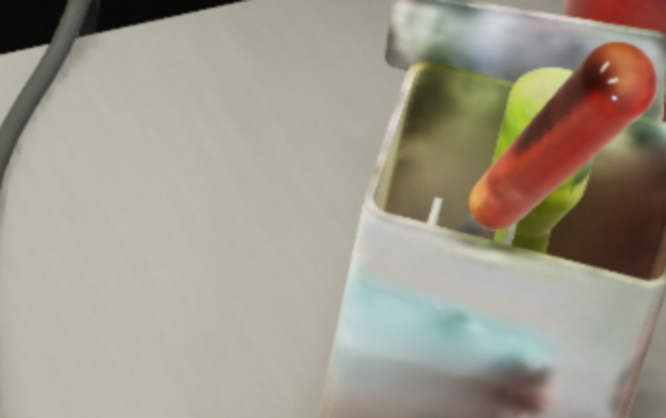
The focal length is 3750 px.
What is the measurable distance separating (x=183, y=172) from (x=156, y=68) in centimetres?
4.4

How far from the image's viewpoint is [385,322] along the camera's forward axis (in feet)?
3.28

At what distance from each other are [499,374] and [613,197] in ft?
0.21

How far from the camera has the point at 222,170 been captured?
1.12 metres

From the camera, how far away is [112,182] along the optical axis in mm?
1109

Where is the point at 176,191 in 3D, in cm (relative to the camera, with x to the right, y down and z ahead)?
(-4.6, -0.5, 111.0)

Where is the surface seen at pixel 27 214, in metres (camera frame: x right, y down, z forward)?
(-0.089, 0.002, 1.095)

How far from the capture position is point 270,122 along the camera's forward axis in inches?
44.75

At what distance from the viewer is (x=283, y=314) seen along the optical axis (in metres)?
1.08

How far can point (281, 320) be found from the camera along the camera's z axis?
1.08 m

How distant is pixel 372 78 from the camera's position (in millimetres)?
1157

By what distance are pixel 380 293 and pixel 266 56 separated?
0.18 meters

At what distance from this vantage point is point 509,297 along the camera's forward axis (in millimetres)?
984
